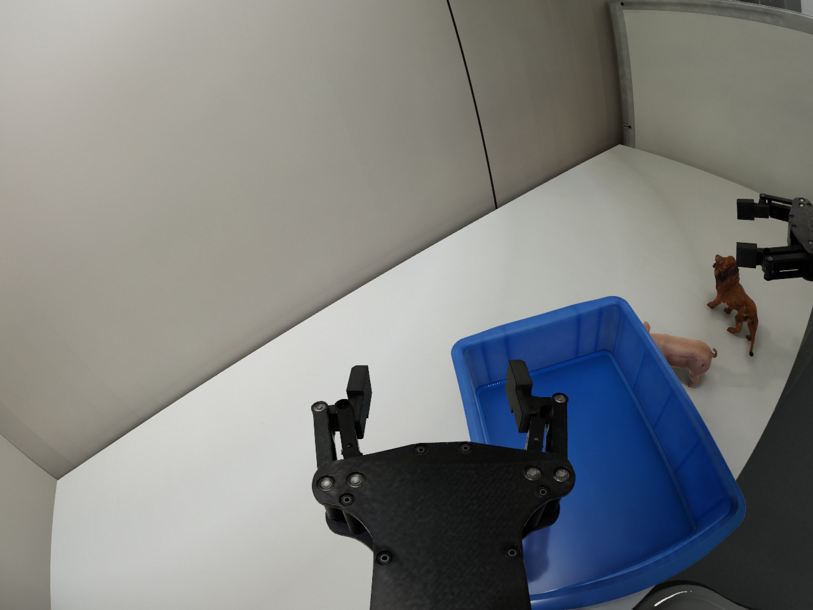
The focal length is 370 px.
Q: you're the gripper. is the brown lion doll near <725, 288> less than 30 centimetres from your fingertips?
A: Nope
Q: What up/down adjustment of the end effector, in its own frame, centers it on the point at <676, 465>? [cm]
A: Down 12 centimetres
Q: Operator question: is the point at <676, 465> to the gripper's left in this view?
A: Nope
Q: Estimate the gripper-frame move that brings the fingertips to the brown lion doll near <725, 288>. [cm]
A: Right 34 centimetres / down 2 centimetres / forward 16 centimetres
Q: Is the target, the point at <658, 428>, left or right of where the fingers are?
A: Right
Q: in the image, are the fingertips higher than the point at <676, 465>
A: Yep
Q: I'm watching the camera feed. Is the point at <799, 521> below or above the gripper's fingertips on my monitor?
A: Below
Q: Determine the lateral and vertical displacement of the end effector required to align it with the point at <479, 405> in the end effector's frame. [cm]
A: Right 6 centimetres / down 15 centimetres
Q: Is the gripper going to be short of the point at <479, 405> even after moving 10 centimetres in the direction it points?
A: Yep
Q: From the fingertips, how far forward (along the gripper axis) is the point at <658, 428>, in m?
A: 0.05 metres
